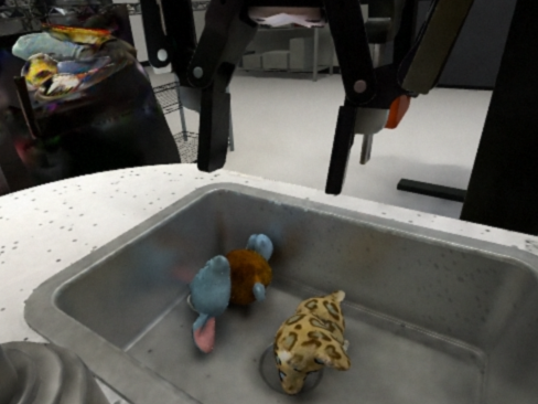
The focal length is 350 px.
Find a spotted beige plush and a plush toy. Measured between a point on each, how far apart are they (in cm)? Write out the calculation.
Spotted beige plush: at (296, 359), depth: about 19.6 cm
Plush toy: at (245, 272), depth: about 26.4 cm
Gap across the image: about 4.5 cm
Depth gap = 26.4 - 19.6 = 6.8 cm
Distance = sqrt(gap across the image^2 + depth gap^2) = sqrt(4.5^2 + 6.8^2) = 8.2 cm
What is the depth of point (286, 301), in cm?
27.7
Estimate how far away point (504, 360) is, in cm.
19.1
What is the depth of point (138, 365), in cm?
15.2
